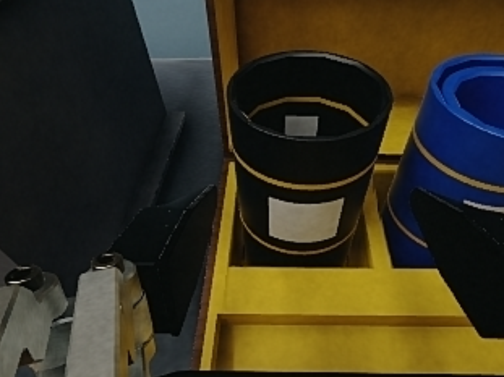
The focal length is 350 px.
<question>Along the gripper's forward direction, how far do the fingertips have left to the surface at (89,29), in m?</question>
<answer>0.103 meters</answer>
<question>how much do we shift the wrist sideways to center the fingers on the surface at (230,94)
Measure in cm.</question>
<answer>3.1 centimeters to the left</answer>
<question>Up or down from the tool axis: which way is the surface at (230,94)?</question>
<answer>Up</answer>
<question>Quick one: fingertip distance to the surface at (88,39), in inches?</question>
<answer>6.4 inches</answer>
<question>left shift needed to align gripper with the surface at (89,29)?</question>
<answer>Yes</answer>
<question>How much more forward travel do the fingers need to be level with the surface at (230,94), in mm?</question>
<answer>17 millimeters</answer>
